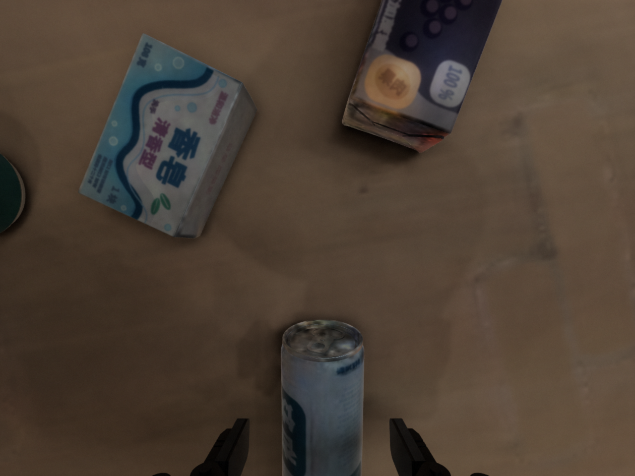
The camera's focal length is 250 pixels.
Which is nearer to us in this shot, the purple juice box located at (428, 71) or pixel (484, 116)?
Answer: The purple juice box located at (428, 71) is closer to the camera.
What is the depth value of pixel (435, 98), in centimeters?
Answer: 13.5 centimeters or so.
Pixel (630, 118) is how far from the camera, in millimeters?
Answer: It's roughly 175 millimeters from the lens.
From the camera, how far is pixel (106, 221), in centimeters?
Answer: I'd estimate 18.1 centimeters.
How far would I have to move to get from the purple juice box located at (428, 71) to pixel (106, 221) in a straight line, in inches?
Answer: Best guess: 8.9 inches.
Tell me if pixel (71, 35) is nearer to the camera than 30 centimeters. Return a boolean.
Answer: True
